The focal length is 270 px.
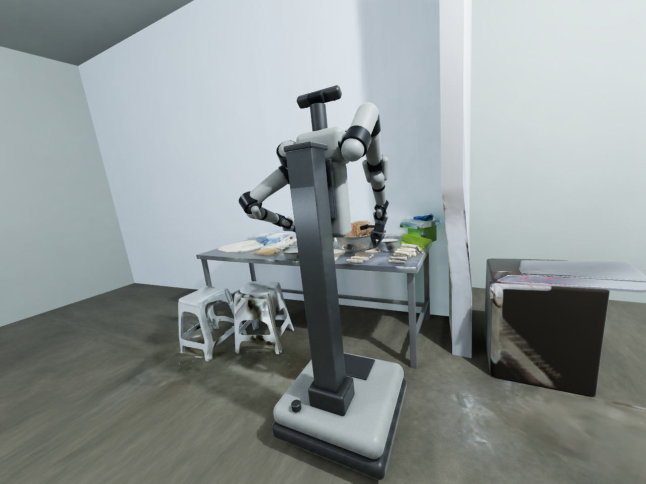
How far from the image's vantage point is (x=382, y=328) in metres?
2.009

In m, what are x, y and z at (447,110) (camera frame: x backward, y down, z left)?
(-1.362, -0.669, -0.636)

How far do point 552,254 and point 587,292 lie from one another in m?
1.274

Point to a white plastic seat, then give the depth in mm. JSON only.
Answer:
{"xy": [267, 308], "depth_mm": 1791}

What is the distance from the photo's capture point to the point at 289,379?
5.162 ft

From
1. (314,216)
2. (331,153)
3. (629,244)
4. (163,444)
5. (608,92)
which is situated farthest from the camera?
(629,244)

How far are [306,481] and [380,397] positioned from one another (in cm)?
41.6

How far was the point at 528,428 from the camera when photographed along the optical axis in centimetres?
113.7

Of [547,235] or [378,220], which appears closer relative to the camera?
[378,220]

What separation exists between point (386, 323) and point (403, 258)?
0.776 m

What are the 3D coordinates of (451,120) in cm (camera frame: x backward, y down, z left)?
(-136.4, -61.8, -65.7)

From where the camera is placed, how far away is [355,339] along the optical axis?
191.5cm

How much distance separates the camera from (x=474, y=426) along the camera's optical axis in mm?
1169

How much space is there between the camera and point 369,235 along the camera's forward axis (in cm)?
177.2

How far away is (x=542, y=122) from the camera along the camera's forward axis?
80.55 inches

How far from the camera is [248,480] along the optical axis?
104.7 centimetres

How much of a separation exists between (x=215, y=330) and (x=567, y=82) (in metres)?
3.285

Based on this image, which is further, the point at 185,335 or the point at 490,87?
the point at 490,87
